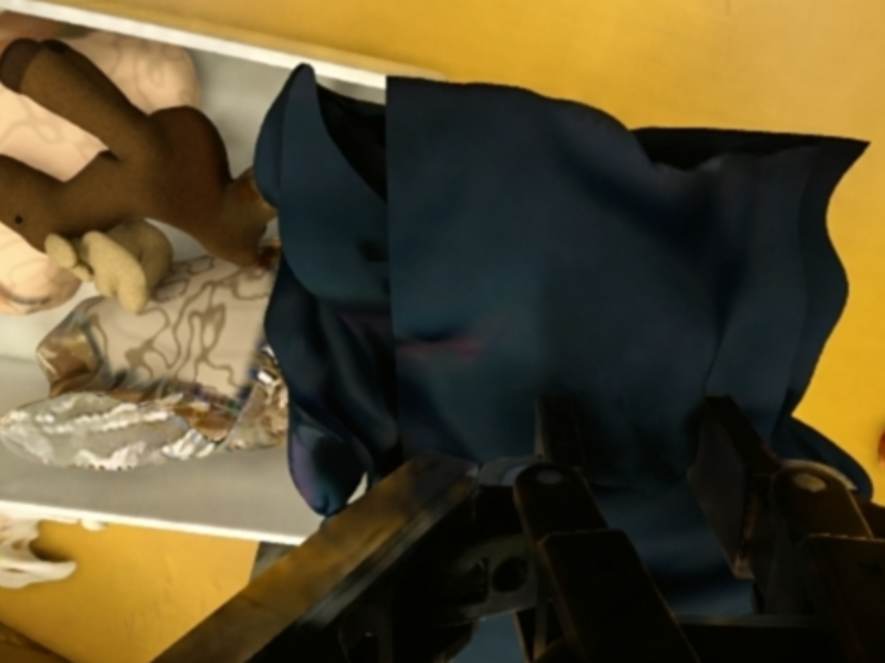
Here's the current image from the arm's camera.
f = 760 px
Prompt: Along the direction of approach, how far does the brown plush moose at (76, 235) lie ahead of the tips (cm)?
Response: 29.5 centimeters

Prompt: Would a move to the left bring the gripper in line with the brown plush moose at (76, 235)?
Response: yes

